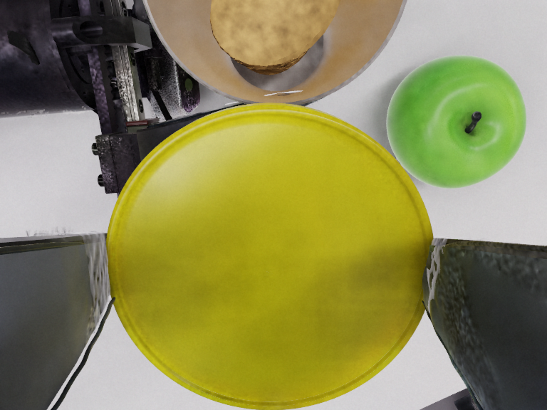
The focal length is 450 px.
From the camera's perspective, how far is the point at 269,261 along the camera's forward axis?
97 millimetres

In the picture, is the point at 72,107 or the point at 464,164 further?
the point at 464,164

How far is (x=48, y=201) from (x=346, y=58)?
0.261 metres

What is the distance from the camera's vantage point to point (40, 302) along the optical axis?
71mm

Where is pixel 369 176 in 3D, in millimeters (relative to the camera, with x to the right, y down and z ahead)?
(19, -6, 92)

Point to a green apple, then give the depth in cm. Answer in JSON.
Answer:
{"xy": [476, 127], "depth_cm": 25.8}

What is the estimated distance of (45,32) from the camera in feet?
0.535

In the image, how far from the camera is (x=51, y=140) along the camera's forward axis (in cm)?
32.3

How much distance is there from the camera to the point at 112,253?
9.6cm

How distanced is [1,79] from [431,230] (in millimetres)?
164

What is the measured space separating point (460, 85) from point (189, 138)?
0.663ft

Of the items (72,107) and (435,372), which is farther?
(435,372)

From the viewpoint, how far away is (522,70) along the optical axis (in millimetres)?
311

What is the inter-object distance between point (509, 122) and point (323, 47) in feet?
0.412

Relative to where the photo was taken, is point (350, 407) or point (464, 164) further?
point (350, 407)

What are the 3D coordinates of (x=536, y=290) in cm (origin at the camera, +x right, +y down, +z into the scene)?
(3.6, 1.2, 6.1)

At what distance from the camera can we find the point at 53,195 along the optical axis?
33.4 centimetres

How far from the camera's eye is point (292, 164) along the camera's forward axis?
9.1 centimetres
